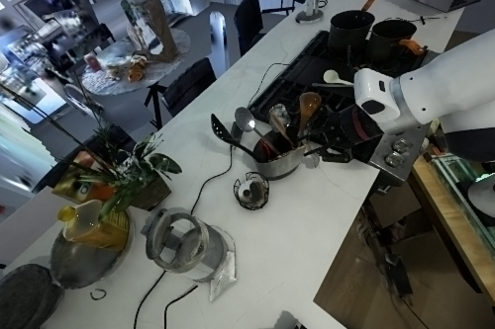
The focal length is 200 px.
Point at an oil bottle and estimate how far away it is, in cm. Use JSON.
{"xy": [112, 231], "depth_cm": 60.0}
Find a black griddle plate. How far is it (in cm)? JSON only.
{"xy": [313, 67], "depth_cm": 102.5}
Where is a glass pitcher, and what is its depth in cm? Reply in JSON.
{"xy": [187, 243], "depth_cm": 63.0}
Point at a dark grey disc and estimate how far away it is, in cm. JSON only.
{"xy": [32, 307], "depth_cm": 61.8}
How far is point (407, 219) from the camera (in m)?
0.990
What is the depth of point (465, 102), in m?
0.259
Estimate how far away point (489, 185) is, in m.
0.684
